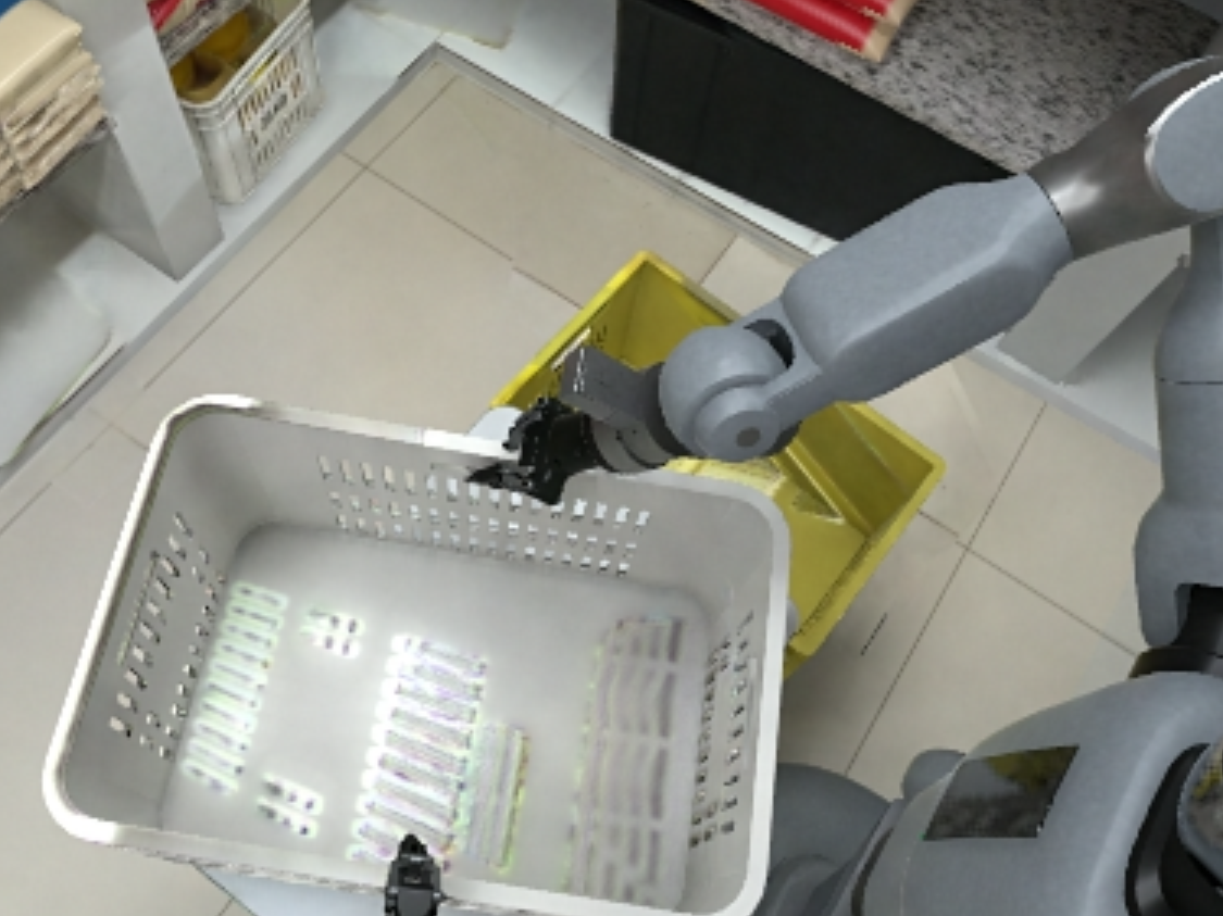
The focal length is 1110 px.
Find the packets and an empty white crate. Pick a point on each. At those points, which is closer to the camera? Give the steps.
Packets: pixel (4, 66), depth ≈ 156.5 cm
Empty white crate: pixel (588, 813), depth ≈ 113.1 cm
Comparison: 113.1 < 156.5
Closer to the camera: empty white crate
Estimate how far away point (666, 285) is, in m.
1.711
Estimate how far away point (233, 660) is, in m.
1.157
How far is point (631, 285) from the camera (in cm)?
172.1
